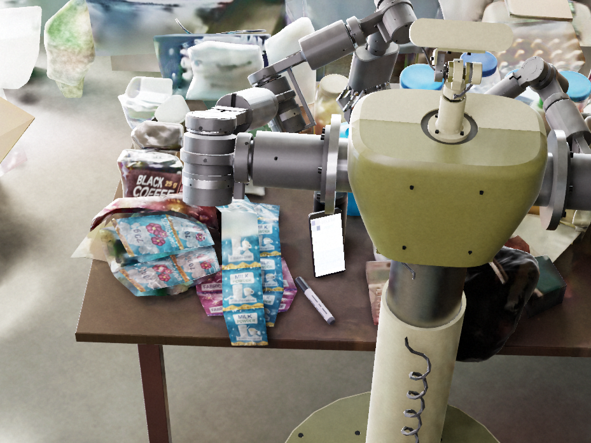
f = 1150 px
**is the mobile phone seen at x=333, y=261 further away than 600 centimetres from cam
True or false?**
false

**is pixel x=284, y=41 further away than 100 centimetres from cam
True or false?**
true

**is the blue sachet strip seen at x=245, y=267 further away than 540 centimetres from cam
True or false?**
false

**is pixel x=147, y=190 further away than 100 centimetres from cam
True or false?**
true

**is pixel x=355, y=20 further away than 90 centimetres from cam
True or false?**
true

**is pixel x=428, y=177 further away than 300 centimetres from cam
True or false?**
false

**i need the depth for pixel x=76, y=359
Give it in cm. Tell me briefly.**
Roughly 323 centimetres.

